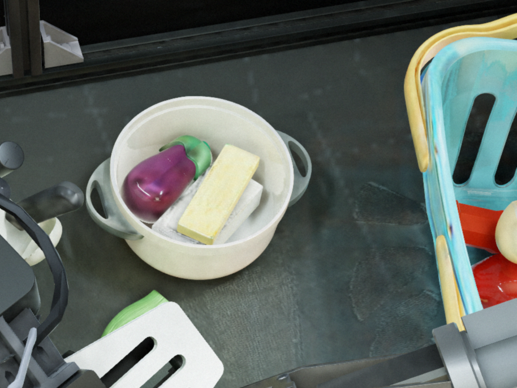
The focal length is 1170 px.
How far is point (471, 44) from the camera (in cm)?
71.2
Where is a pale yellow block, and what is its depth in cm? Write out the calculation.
Position in the image: (214, 222)
Endpoints: (193, 182), (240, 225)
Apparent size = √((240 − 193)² + (225 − 182)²) = 64 px
Physical size ≈ 4.2 cm
Distance = focal length × physical size ÷ apparent size = 1170 × 4.2 ÷ 64 = 76.8 cm
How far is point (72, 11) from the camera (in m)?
0.802
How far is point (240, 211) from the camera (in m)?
0.756
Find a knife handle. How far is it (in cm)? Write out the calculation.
Position in the image: (67, 194)
Endpoints: (45, 189), (57, 216)
Apparent size = √((57 − 45)² + (216 − 189)²) = 30 px
Physical size ≈ 1.6 cm
Distance = focal length × physical size ÷ apparent size = 1170 × 1.6 ÷ 30 = 62.4 cm
